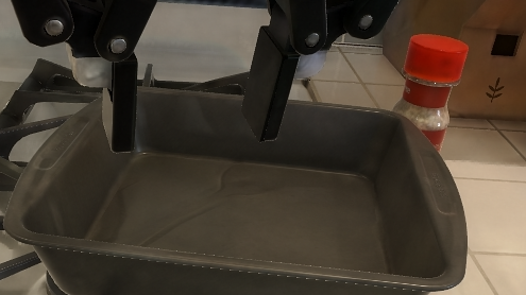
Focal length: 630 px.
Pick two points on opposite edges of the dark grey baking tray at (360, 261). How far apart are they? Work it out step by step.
Real size ≈ 23.4 cm
Opposite edges: (20, 176), (467, 233)
Apparent size = √((467 − 20)² + (233 − 176)²) = 451 px
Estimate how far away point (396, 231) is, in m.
0.376
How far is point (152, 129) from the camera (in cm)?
47.6
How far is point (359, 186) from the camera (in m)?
0.455
